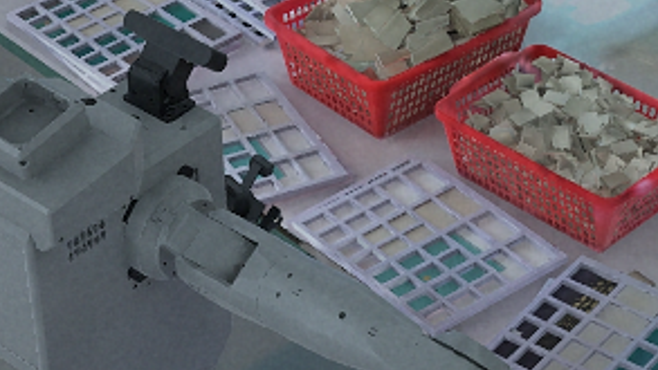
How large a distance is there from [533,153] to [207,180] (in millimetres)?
1185

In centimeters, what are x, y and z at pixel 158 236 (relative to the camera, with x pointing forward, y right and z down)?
(278.6, -24.3, 7.4)

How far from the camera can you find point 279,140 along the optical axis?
4149 mm

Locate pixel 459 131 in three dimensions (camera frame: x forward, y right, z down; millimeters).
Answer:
(3937, 262, -108)

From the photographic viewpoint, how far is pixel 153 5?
14.935 ft

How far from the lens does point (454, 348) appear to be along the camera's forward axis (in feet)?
8.214

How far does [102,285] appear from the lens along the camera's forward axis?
2810mm

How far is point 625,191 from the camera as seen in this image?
3.745m

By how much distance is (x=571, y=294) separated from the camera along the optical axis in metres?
3.718

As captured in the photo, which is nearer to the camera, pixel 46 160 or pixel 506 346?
pixel 46 160

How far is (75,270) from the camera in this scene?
274.7cm

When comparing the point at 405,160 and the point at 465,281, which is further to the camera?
the point at 405,160

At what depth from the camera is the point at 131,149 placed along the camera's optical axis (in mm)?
2664

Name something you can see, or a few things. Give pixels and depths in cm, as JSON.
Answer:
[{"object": "white grid tray", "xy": [432, 229], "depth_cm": 388.5}, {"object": "red basket", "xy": [382, 93], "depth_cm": 405.8}, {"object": "tile", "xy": [486, 5], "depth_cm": 417.7}]

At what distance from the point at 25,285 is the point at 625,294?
1.389 meters

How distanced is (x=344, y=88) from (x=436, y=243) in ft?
1.564

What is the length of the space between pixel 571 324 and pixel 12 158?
4.538ft

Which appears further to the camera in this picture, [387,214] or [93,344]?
[387,214]
